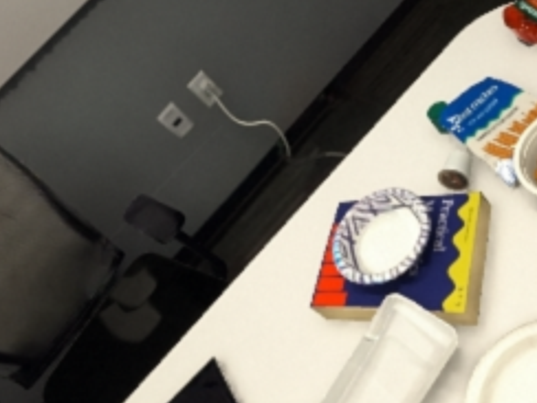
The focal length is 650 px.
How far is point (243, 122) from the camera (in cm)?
220.2
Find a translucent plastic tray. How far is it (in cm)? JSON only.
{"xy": [355, 399], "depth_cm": 86.3}
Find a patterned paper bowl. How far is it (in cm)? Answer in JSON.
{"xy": [406, 227], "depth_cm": 94.5}
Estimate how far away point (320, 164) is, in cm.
229.7
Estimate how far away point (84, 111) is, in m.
1.93
